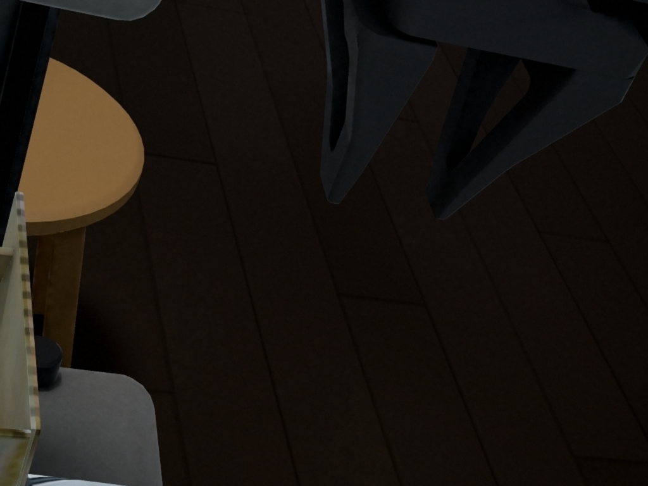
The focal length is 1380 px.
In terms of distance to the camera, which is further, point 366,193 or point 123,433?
point 366,193

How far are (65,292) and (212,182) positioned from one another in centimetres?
62.9

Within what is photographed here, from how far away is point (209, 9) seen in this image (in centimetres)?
230.3

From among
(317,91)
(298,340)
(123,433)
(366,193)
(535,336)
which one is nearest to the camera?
(123,433)

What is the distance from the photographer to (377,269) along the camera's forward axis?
185.8cm

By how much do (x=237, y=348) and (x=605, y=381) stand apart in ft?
1.693

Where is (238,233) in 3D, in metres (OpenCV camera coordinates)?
(-0.112, -0.012, 1.820)

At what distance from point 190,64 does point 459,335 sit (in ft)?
2.122

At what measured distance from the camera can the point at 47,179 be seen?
1.225 metres

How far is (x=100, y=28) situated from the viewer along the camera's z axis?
2.132 meters

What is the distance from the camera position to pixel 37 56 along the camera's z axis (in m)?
0.830

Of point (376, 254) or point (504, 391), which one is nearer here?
point (504, 391)

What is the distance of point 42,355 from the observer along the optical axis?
1.182m

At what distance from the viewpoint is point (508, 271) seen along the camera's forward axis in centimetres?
196.1

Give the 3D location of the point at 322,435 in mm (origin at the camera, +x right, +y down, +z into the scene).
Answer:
(-2, 218, 1561)

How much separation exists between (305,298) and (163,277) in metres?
0.186

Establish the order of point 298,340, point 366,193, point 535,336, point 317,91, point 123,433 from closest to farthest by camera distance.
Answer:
point 123,433
point 298,340
point 535,336
point 366,193
point 317,91

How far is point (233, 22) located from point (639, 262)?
770mm

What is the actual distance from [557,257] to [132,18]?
1.408 m

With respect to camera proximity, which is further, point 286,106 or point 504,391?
point 286,106

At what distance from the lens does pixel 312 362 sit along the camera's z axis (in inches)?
65.30

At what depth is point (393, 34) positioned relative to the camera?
34.3cm

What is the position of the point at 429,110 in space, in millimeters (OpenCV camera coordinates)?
(175, -219, 2272)
